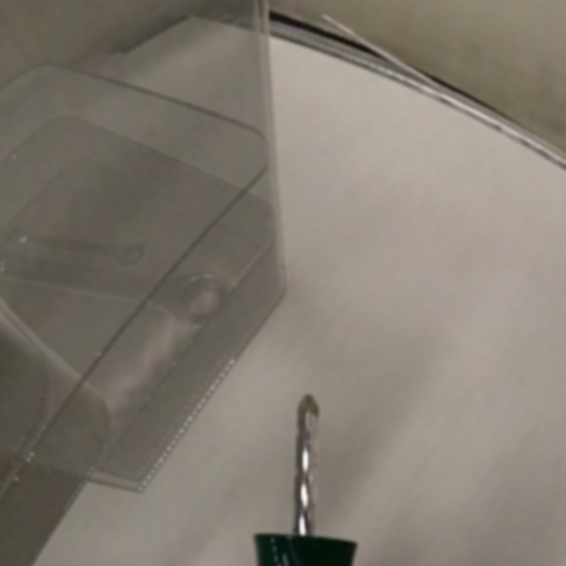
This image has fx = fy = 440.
Query: Find the depth of the spot at pixel x=508, y=414. No need to be exact.
Result: Roughly 23 centimeters
Query: Depth to the spot at pixel x=367, y=348, please. No need to be exact.
Result: Roughly 26 centimeters
Query: which of the spot at pixel x=395, y=161 and the spot at pixel x=314, y=63 does the camera see from farther away
Result: The spot at pixel x=314, y=63
